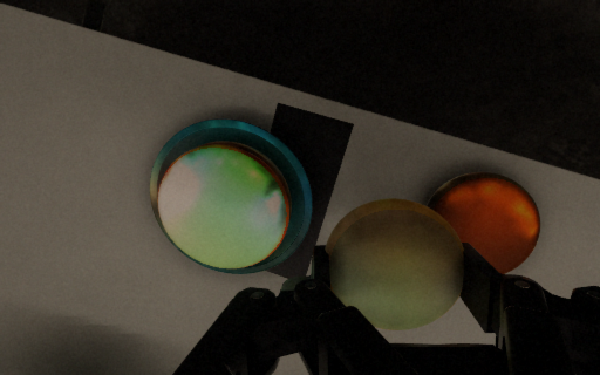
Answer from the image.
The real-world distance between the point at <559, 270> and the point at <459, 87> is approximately 83 cm.
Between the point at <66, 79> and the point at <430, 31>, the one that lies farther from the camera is the point at <430, 31>.
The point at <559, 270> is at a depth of 22 cm.
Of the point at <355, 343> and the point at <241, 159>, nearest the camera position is the point at <355, 343>.
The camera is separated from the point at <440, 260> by 15 cm.
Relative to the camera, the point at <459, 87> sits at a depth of 93 cm.
